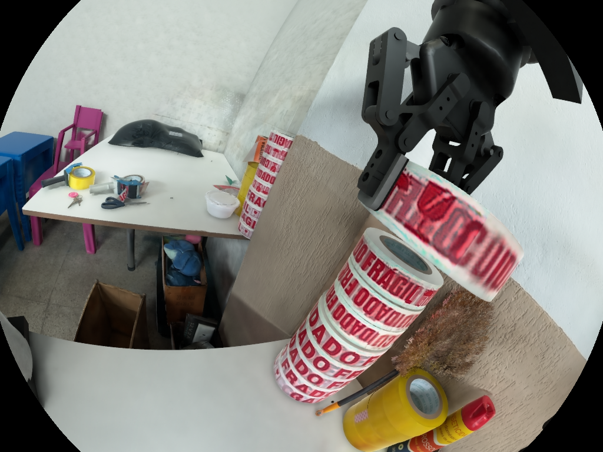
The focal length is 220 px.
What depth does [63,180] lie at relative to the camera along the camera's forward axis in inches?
17.40

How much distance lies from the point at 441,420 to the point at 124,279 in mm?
1631

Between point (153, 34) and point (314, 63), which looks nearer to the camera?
point (314, 63)

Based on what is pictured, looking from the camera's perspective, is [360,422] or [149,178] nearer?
[360,422]

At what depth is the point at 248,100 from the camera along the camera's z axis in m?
1.45

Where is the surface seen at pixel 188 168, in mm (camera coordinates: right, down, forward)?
(-651, -331, 1114)

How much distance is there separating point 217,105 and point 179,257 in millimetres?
1269

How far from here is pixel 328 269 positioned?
431 mm

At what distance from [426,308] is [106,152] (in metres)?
1.55

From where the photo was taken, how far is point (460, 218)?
88mm

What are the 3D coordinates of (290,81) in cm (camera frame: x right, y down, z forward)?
(-5.9, -74.1, 94.7)

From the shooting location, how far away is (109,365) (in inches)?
8.29

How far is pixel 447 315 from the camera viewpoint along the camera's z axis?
232 millimetres

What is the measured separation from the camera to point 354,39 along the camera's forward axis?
44.0 cm

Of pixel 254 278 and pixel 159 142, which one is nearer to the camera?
pixel 254 278

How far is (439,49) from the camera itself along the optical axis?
8.0cm

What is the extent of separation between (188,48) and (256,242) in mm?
1622
